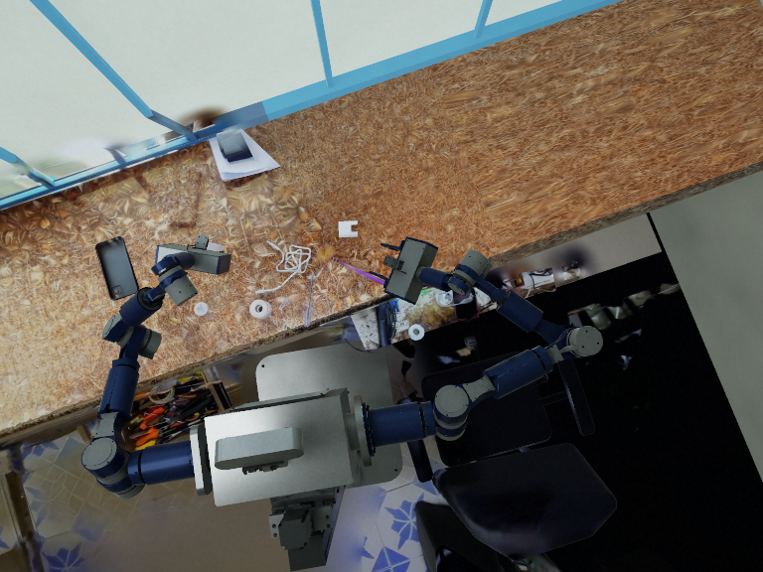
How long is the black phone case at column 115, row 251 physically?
Roughly 0.6 feet at its longest.

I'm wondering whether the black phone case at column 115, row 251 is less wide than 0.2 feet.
no

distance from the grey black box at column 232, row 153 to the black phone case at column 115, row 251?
1.4 feet or so.

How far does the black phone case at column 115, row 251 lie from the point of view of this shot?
It's roughly 5.2 feet from the lens.

